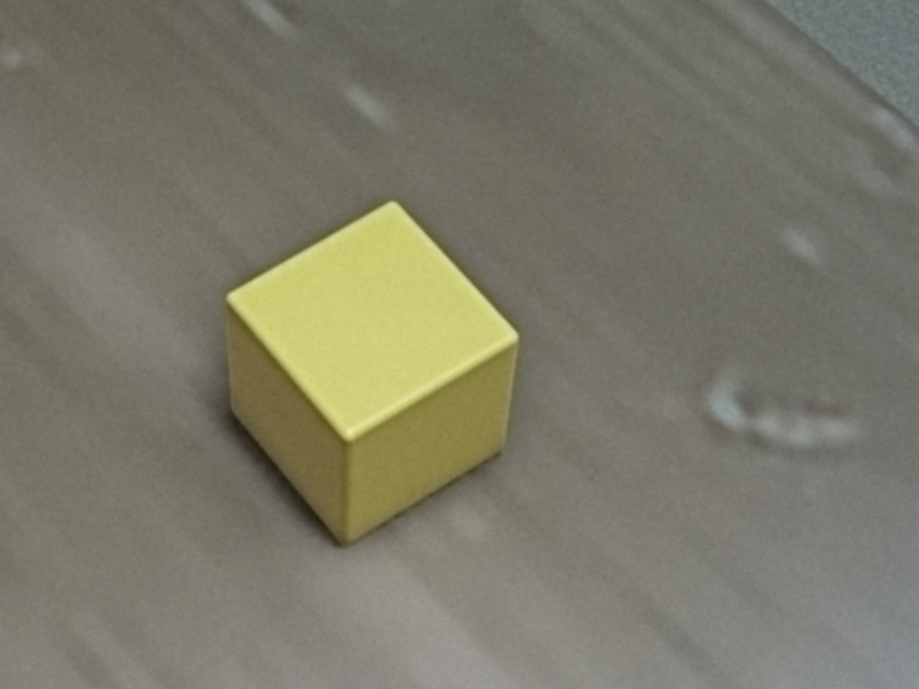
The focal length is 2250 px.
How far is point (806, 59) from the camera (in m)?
0.340
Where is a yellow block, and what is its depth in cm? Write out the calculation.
Location: (385, 384)
Edge pixels: (300, 252), (444, 484)
Apparent span = sqrt((444 - 300)^2 + (484 - 252)^2) = 273 px
Real span: about 3.7 cm
Depth = focal length * real span / apparent span = 2250 * 3.7 / 273 = 30.5 cm
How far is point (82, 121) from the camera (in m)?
0.339
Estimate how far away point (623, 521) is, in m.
0.300
